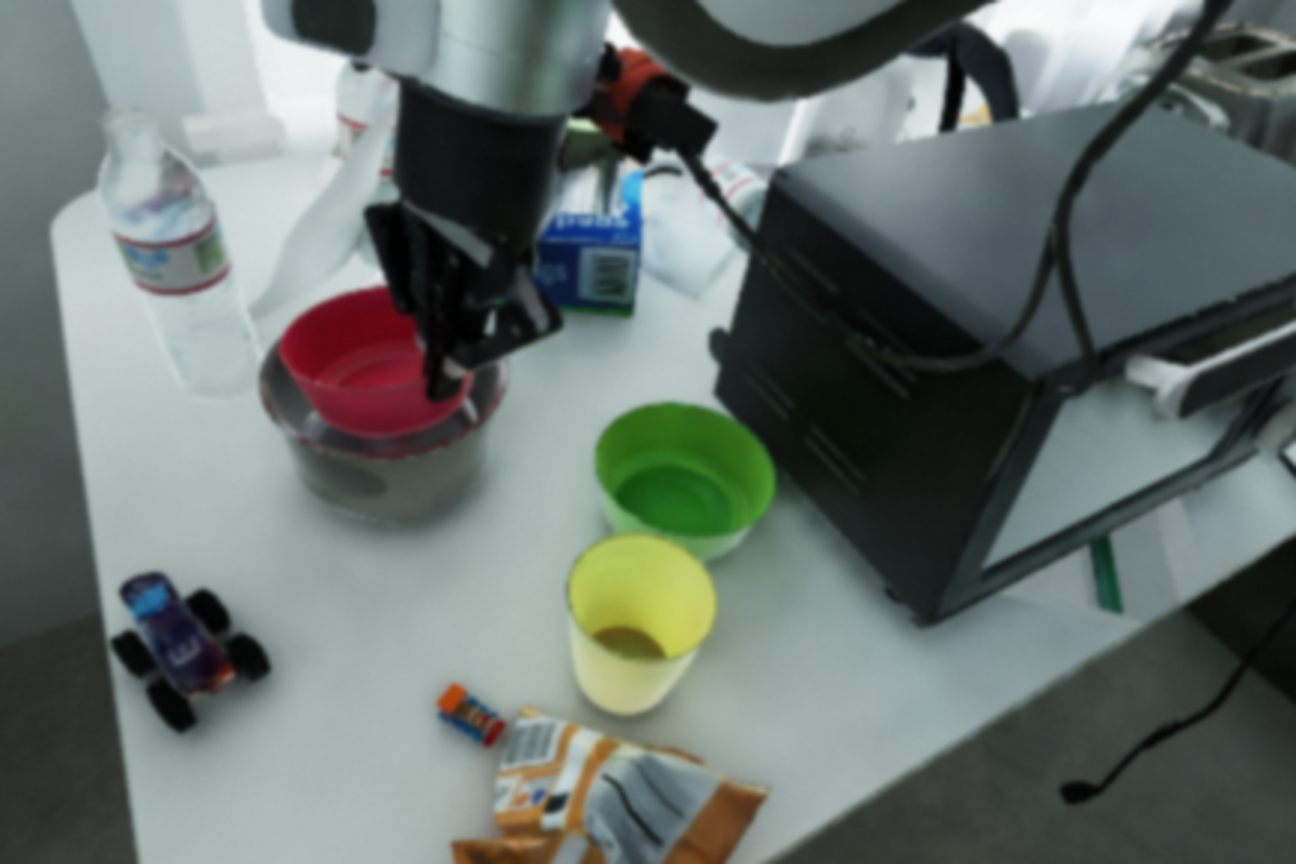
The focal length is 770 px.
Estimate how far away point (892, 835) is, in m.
1.126
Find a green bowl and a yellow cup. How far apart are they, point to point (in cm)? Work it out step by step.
Green bowl: pixel (665, 466), depth: about 56.1 cm
Yellow cup: pixel (659, 624), depth: about 45.1 cm
Gap in the image plane: about 9.4 cm
Depth gap = 56.1 - 45.1 = 11.0 cm
Distance = sqrt(gap in the image plane^2 + depth gap^2) = sqrt(9.4^2 + 11.0^2) = 14.5 cm
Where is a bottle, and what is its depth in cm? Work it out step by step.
Pixel: (138, 180)
Opposite edges: (115, 107), (240, 398)
Span in the image = sqrt((240 - 115)^2 + (398 - 107)^2) = 317 px
Physical span: about 19.8 cm
Depth = focal length * physical span / span in the image = 770 * 19.8 / 317 = 48.1 cm
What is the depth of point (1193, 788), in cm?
121.4
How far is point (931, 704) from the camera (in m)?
0.452
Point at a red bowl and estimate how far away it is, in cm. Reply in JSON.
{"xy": [361, 361], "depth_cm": 52.3}
